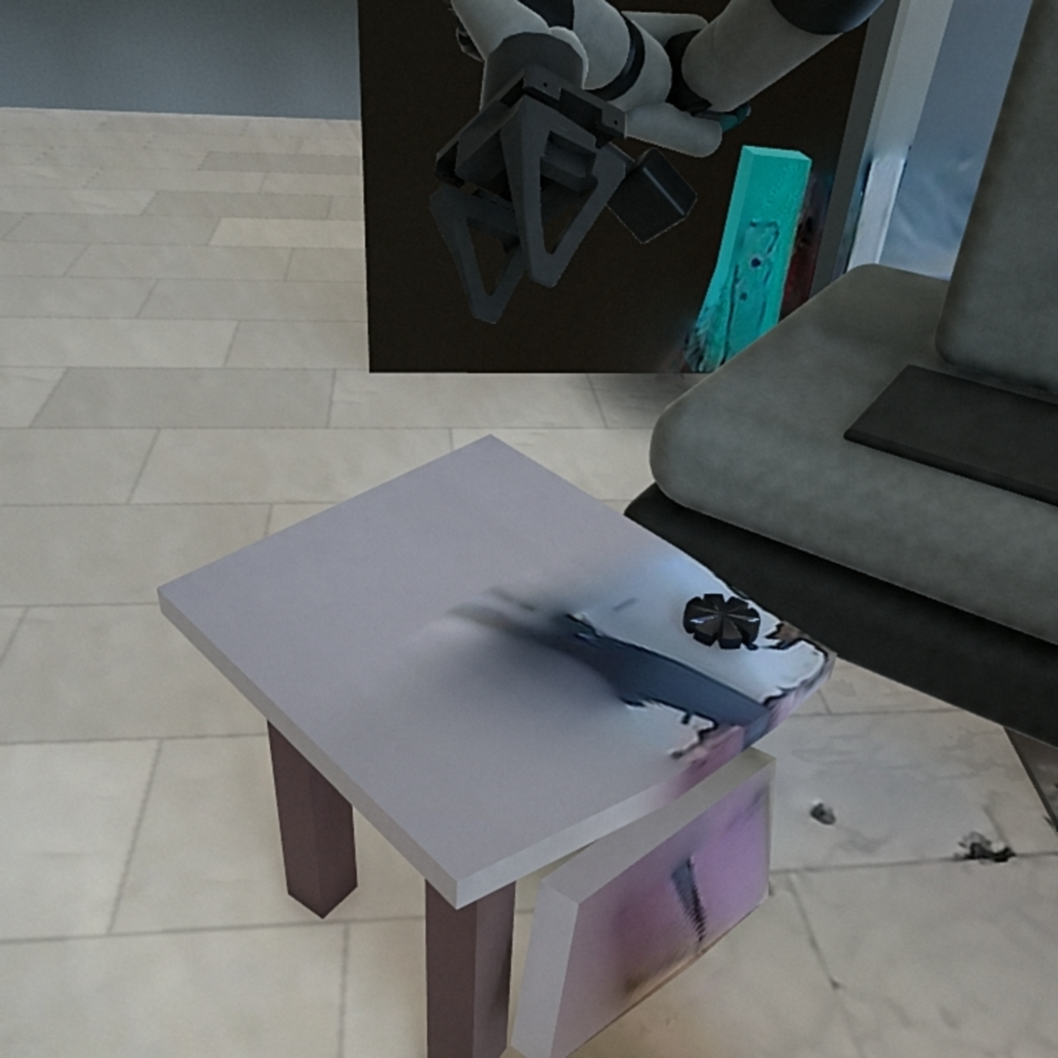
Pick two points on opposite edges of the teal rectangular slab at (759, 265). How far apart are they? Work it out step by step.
True span: about 8.0 cm
Edges: (719, 254), (787, 273)
Apparent span = sqrt((787 - 719)^2 + (273 - 254)^2) = 71 px
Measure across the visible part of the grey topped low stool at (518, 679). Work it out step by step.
True span: about 29.1 cm
Edges: (420, 465), (661, 987)
Apparent span = sqrt((661 - 420)^2 + (987 - 465)^2) = 575 px
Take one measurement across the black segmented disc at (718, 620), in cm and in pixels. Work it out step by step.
True span: about 3.3 cm
Edges: (683, 614), (758, 628)
Apparent span = sqrt((758 - 683)^2 + (628 - 614)^2) = 76 px
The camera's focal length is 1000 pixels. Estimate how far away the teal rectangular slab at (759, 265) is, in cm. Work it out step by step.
Depth = focal length * true span / apparent span = 1000 * 8.0 / 71 = 112.7 cm
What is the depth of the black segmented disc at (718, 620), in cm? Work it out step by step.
Depth = focal length * true span / apparent span = 1000 * 3.3 / 76 = 43.4 cm
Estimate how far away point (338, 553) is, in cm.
49.0
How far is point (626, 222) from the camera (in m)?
0.612
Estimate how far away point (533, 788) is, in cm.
36.4
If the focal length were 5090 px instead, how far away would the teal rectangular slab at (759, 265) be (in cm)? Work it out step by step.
Depth = focal length * true span / apparent span = 5090 * 8.0 / 71 = 573.5 cm
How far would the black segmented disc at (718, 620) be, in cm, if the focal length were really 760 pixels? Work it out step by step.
Depth = focal length * true span / apparent span = 760 * 3.3 / 76 = 33.0 cm
